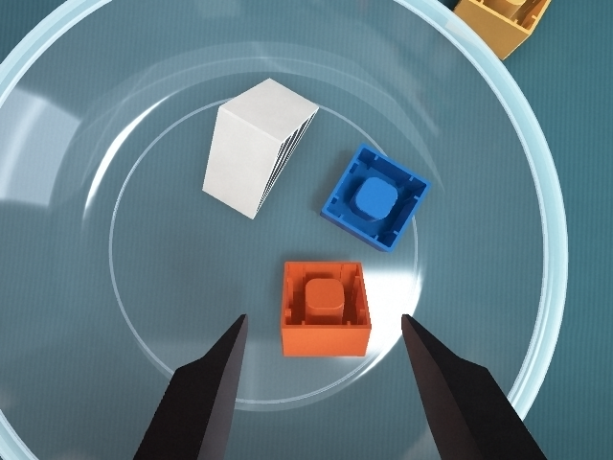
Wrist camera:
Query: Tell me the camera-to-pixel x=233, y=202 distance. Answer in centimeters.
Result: Around 15.2 centimeters.
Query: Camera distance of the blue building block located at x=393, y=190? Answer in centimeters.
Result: Around 13.1 centimeters.
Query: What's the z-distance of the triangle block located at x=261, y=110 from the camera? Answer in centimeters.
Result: Around 13.4 centimeters.
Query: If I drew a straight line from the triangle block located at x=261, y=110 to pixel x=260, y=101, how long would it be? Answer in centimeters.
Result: Around 0.7 centimeters.
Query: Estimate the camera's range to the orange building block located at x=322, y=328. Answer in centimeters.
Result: Around 11.6 centimeters.
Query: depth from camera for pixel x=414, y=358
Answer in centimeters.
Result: Around 10.6 centimeters.
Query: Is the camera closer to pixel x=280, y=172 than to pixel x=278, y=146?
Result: No.
